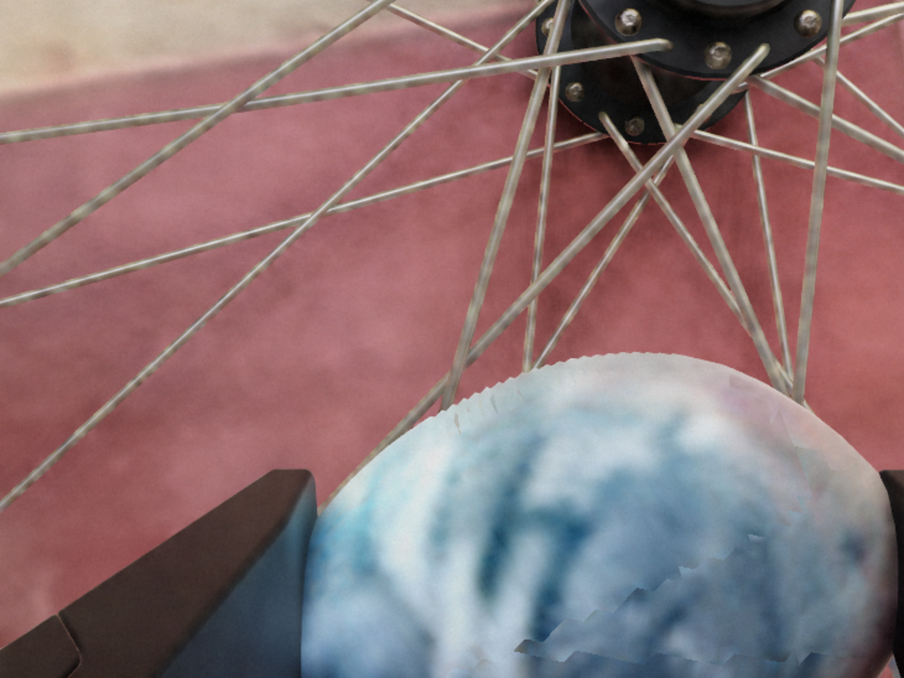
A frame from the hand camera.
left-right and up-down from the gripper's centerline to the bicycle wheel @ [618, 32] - 0.8cm to the right, 4.1cm up
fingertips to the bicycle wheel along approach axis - 6.0cm
